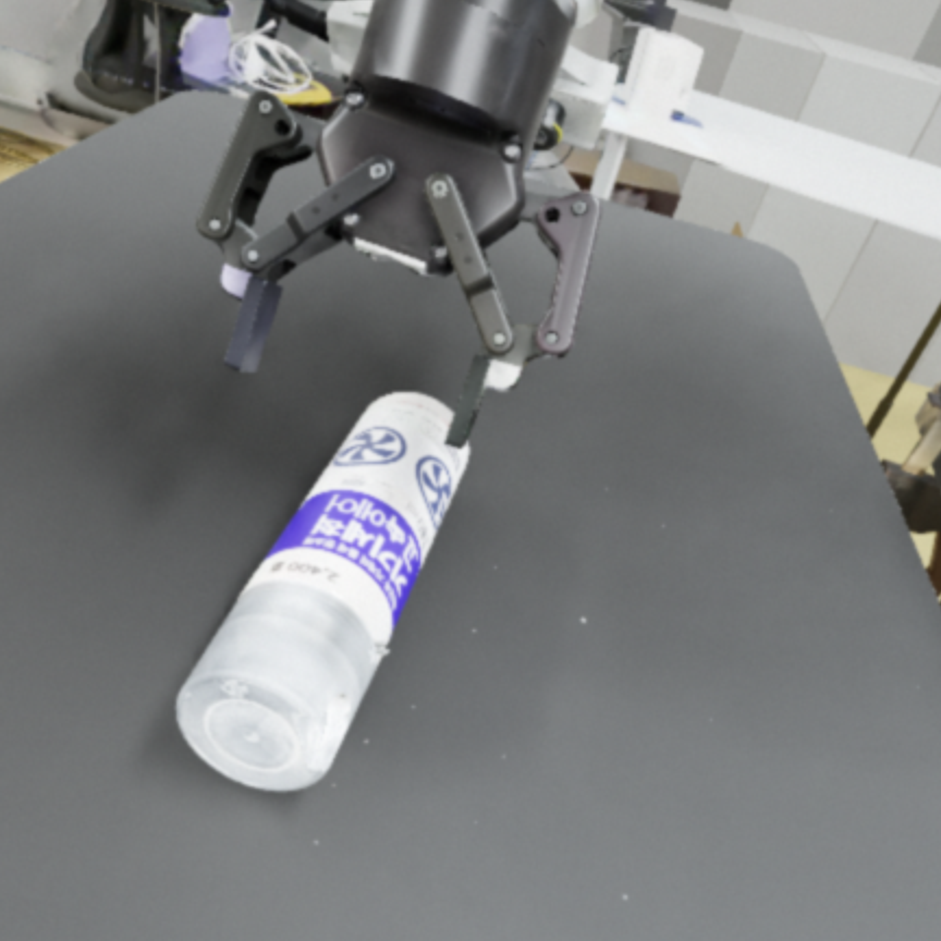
How broad is the clear cylindrical container at (295, 634), in centimetres? Roughly is fine. Digits only. Answer: 6
i need the depth for the clear cylindrical container at (295, 634)
(Unit: centimetres) Roughly is fine. Digits only. Answer: 32
